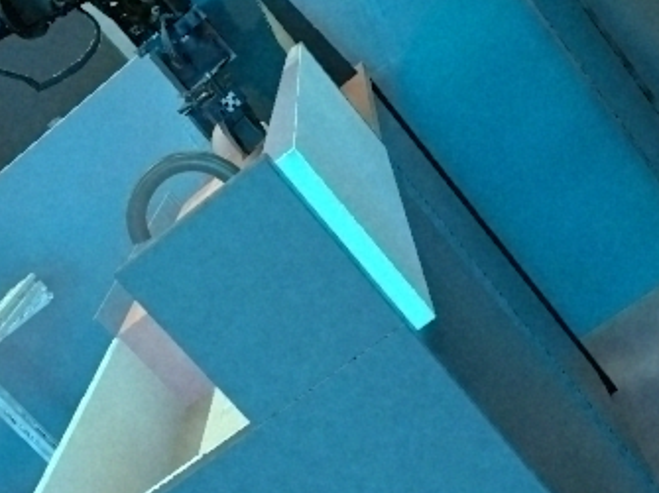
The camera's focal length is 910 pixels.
Quick one: depth of the surface at <219, 328>? -> 41.7 centimetres or so.
Quick one: depth of the surface at <191, 65>? -> 64.5 centimetres or so.
Quick one: depth of the surface at <423, 317>? -> 42.6 centimetres or so.
Quick one: depth of the surface at <244, 387>? -> 42.8 centimetres or so.
Quick one: depth of the surface at <288, 382>? -> 42.6 centimetres or so.
